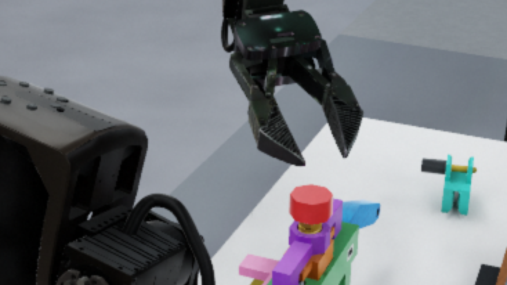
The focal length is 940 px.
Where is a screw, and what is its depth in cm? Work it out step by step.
Pixel: (315, 204)
Endpoints: (310, 184), (310, 233)
Size in pixels = 233 - 184 = 49 px
Physical size: about 4.2 cm
Distance = focal length * physical size / size in pixels = 940 * 4.2 / 49 = 80.6 cm
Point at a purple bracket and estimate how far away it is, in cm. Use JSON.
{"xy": [318, 242], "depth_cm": 79.9}
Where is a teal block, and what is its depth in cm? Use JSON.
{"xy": [451, 186], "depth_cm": 108.9}
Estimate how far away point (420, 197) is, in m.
1.133
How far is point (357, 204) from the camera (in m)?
0.930
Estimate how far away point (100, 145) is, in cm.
49.9
